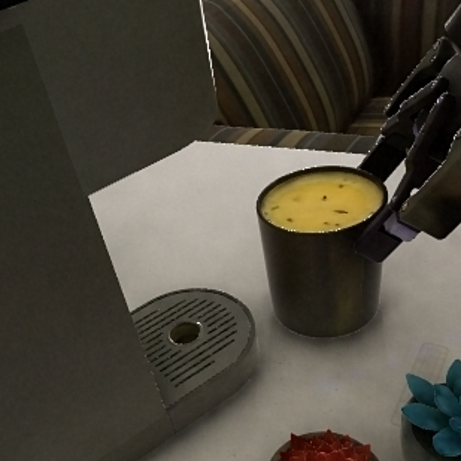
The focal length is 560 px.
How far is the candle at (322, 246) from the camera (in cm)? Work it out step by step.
Physical size ≈ 13.0 cm
Endpoints: (322, 165), (322, 338)
Size in the image = 338 - 165 = 173 px
Distance = focal length × physical size / size in the image = 560 × 13.0 / 173 = 42.1 cm
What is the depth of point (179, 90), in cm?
26.3
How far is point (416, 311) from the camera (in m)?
0.429
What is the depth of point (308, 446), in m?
0.286
